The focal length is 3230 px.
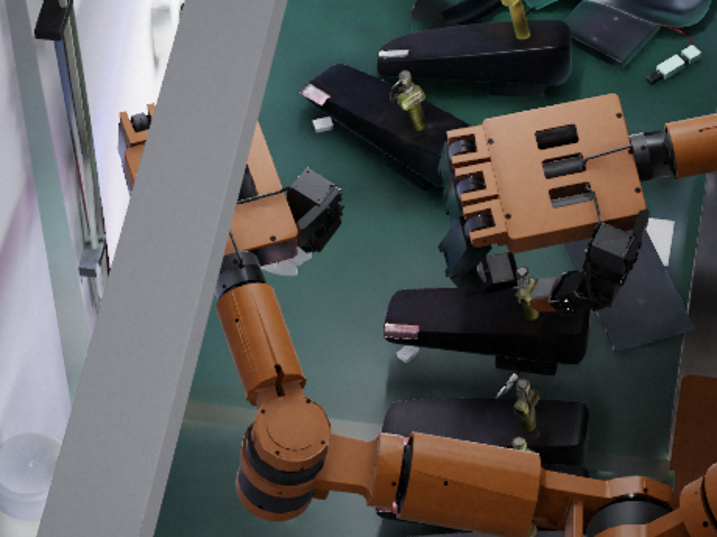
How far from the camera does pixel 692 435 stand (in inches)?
141.47

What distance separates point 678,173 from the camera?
283.0 centimetres

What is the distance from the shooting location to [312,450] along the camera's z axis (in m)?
2.58

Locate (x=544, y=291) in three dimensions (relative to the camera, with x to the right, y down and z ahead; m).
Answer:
(0.168, 0.021, 2.904)

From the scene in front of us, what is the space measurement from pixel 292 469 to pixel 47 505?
0.70 metres

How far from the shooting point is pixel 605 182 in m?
2.82

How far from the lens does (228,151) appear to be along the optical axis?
6.782 feet

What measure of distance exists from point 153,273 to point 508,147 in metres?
0.87

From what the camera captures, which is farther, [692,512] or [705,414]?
[705,414]

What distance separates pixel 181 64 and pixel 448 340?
0.91 metres

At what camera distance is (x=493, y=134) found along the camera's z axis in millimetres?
2838

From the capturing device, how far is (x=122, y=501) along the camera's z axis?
190.1 cm

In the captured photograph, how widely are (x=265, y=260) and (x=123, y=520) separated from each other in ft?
2.65

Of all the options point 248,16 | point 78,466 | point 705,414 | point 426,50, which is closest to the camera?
point 78,466

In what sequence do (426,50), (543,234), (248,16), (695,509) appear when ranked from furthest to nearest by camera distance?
(426,50)
(543,234)
(695,509)
(248,16)

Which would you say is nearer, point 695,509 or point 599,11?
point 695,509

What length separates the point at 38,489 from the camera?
8.709ft

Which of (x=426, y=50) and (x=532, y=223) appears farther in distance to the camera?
(x=426, y=50)

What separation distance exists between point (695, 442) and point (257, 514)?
1.04 metres

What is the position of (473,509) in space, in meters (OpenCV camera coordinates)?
(0.093, 0.196, 2.612)

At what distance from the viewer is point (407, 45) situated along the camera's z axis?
3247 millimetres

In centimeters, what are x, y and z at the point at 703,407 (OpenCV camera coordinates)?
(38.7, 15.5, 361.7)

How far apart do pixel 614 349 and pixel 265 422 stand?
56.4 cm
